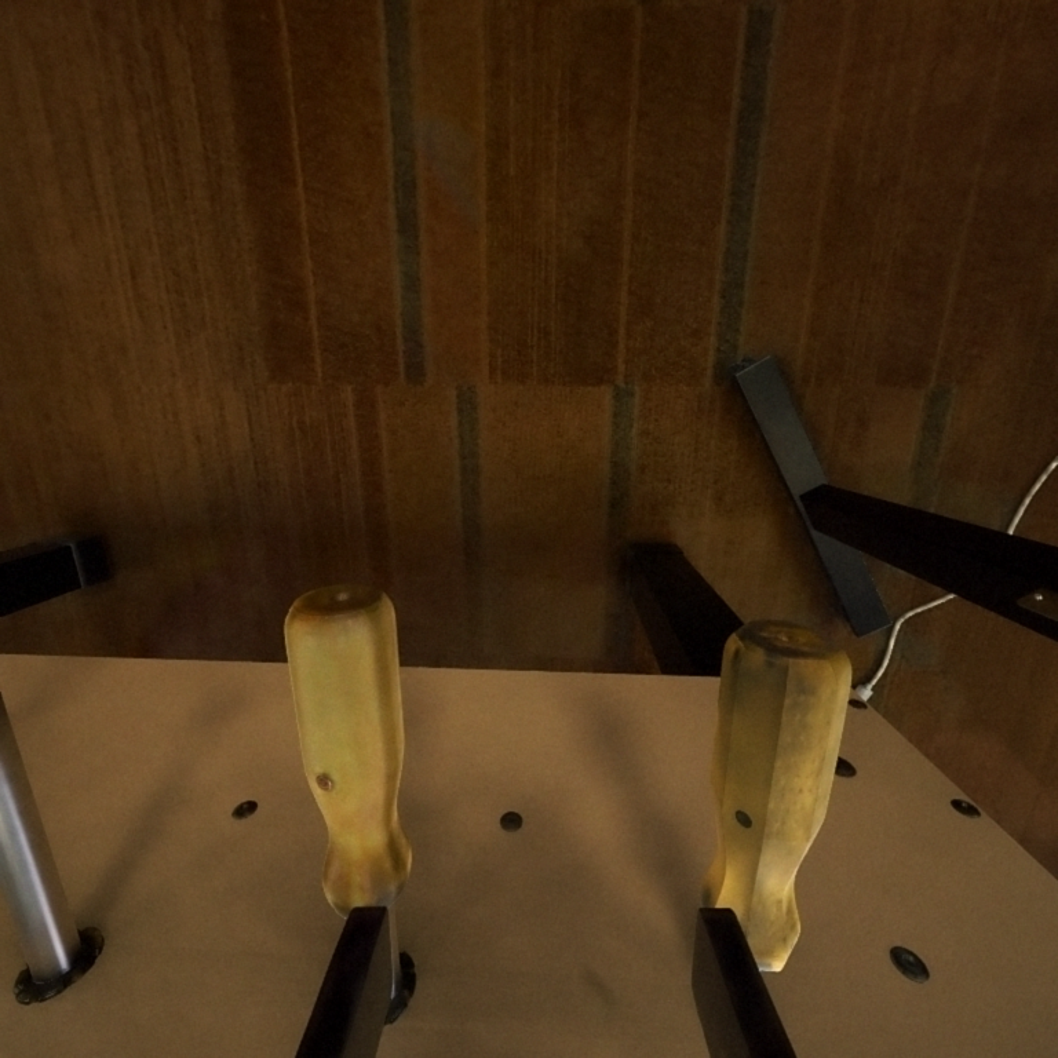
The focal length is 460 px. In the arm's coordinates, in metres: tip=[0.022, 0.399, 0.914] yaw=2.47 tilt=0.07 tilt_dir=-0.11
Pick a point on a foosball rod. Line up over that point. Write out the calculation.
Foosball rod: at (354, 712)
Where the gripper would land: (556, 465)
Offset right in the picture ≈ -0.061 m
Offset up in the picture ≈ 0.011 m (measured parallel to the ground, though from here the point appears below the landing spot)
Picture right, in the arm's axes = (cos(yaw), sin(yaw)) = (cos(2.47), sin(2.47)) = (-0.783, 0.622)
Picture up, in the arm's axes = (-sin(yaw), cos(yaw)) = (-0.622, -0.783)
Move = offset right · picture right + offset up · picture up = -0.061 · (-0.783, 0.622) + 0.011 · (-0.622, -0.783) = (0.041, -0.047) m
New position = tip + move = (0.022, 0.399) + (0.041, -0.047) = (0.063, 0.352) m
Length of the move = √(0.041² + (-0.047)²) = 0.062 m
Lined up before moving (within 0.02 m)? 0.062 ≥ 0.02, so no
